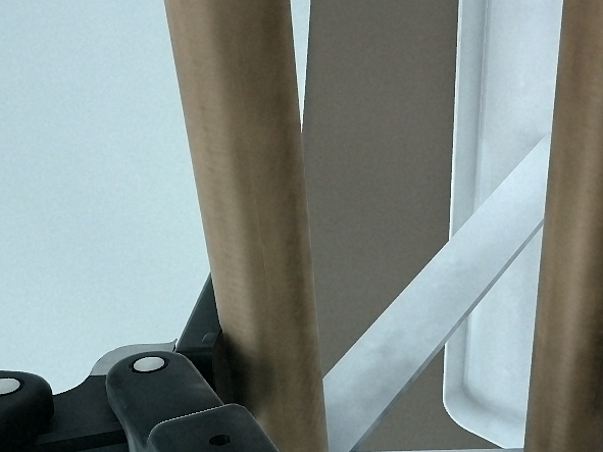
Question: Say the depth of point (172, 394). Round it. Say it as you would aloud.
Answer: Thirteen centimetres

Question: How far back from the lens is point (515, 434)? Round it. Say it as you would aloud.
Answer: Thirty-four centimetres

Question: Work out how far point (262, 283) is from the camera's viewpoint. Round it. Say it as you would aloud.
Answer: Fourteen centimetres

